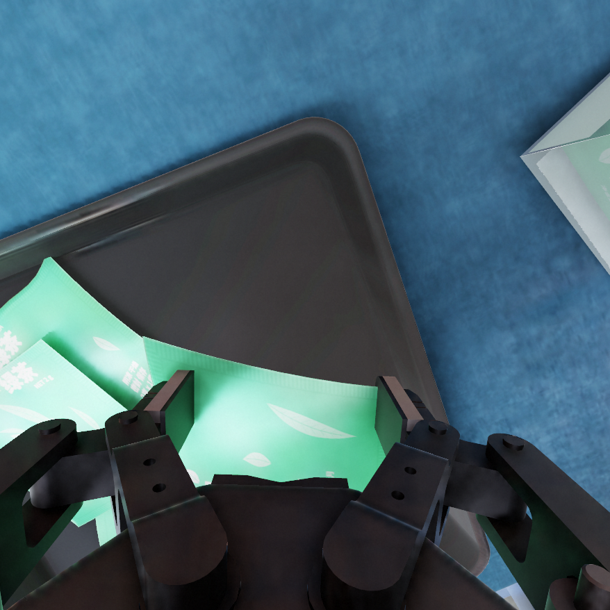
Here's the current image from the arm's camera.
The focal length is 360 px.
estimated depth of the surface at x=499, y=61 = 183 mm
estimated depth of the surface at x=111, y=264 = 192 mm
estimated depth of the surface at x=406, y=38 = 178 mm
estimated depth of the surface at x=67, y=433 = 93 mm
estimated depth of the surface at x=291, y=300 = 203 mm
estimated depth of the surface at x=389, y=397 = 127 mm
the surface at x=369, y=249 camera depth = 179 mm
